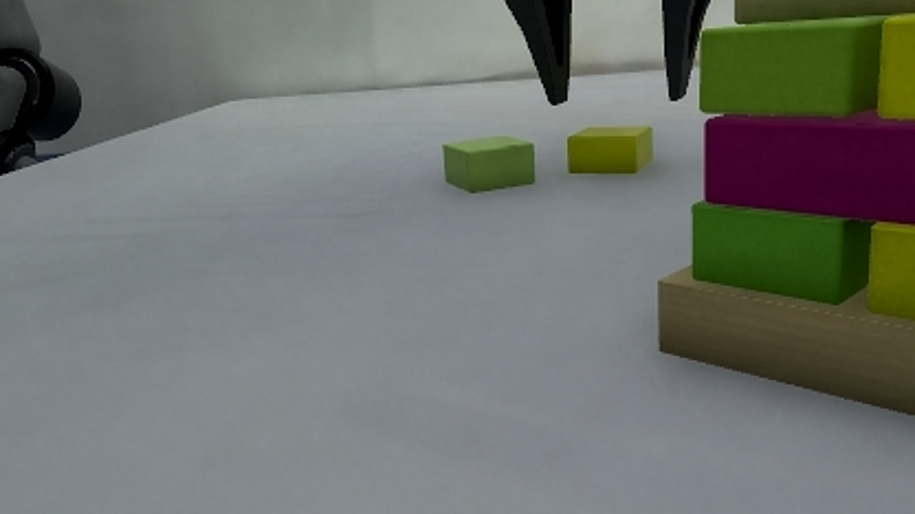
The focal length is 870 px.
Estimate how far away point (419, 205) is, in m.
0.32
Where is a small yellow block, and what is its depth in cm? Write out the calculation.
Position in the image: (621, 152)
Endpoints: (568, 149), (652, 149)
Size in the image = 652 - 568 = 84 px
Real size ≈ 3.6 cm
Depth = focal length * real size / size in the image = 870 * 3.6 / 84 = 37.3 cm
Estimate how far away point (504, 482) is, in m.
0.13
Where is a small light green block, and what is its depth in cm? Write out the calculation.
Position in the image: (480, 159)
Endpoints: (444, 170), (534, 158)
Size in the image = sqrt((534 - 444)^2 + (170 - 158)^2) = 91 px
Real size ≈ 3.7 cm
Depth = focal length * real size / size in the image = 870 * 3.7 / 91 = 35.4 cm
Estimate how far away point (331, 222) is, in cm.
30.5
